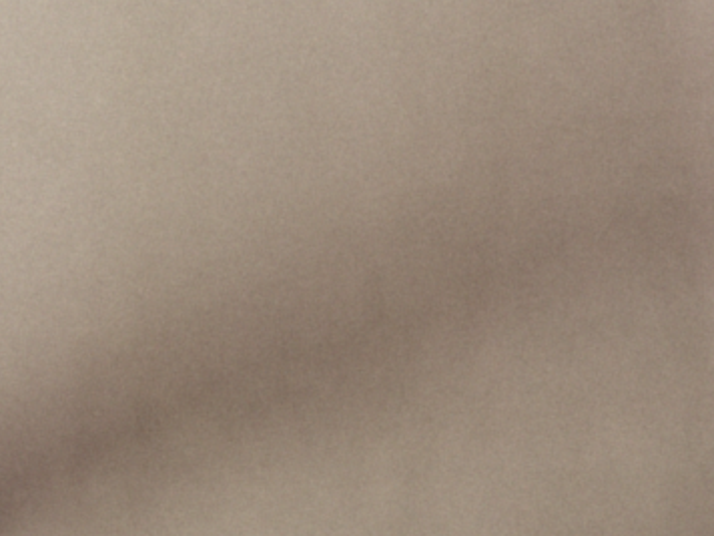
What's the camera's distance to the spot at (203, 336)? No need to be exact. 0.08 metres.
How far is the spot at (153, 101) located from the spot at (147, 416)? No need to be exact. 0.02 metres.
Please determine how far apart the spot at (277, 274) and the spot at (512, 37) are. No need to be exact. 0.02 metres.
What's the depth to the spot at (512, 37)? No need to be exact. 0.08 metres.
What distance separates the spot at (153, 101) from the camera? No need to be exact. 0.08 metres.
